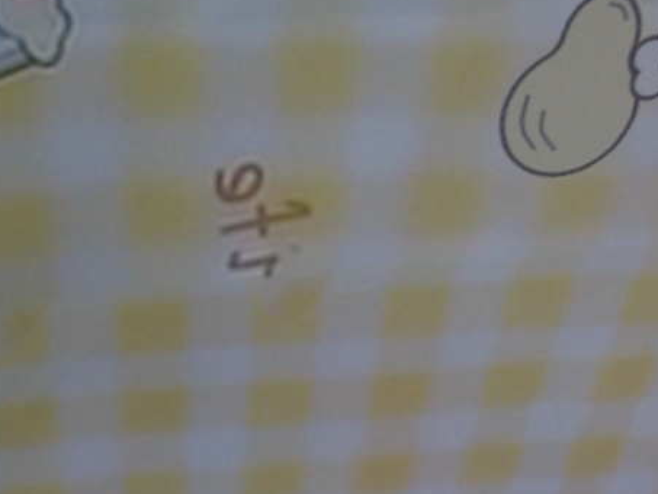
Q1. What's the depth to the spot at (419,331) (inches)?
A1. Around 14.3 in.

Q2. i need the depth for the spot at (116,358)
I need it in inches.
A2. Estimated at 13.5 in.

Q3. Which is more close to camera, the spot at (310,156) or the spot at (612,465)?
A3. The spot at (310,156) is closer.

